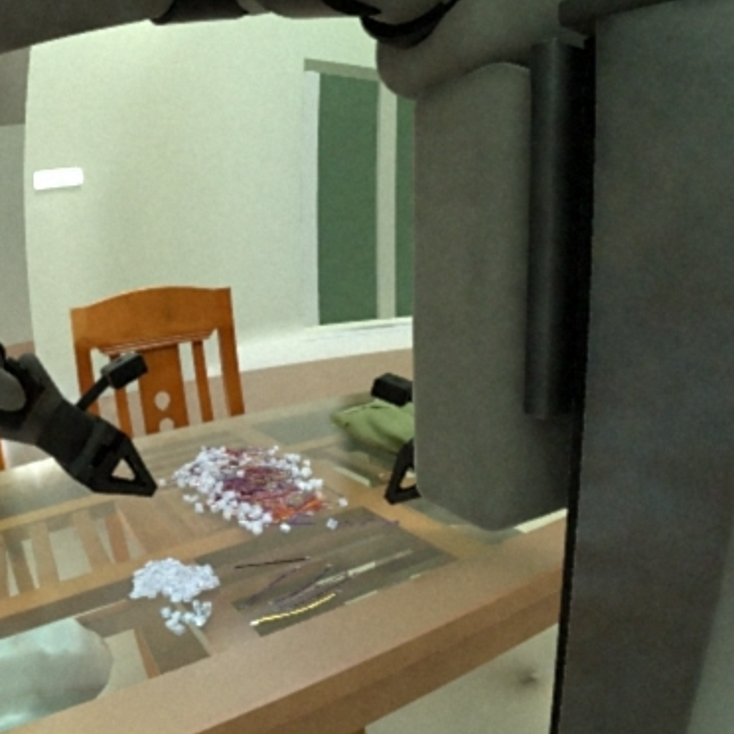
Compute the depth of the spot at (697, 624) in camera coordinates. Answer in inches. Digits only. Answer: 10.3
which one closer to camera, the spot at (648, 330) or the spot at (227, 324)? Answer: spot at (648, 330)
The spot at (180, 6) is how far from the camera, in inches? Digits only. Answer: 13.4
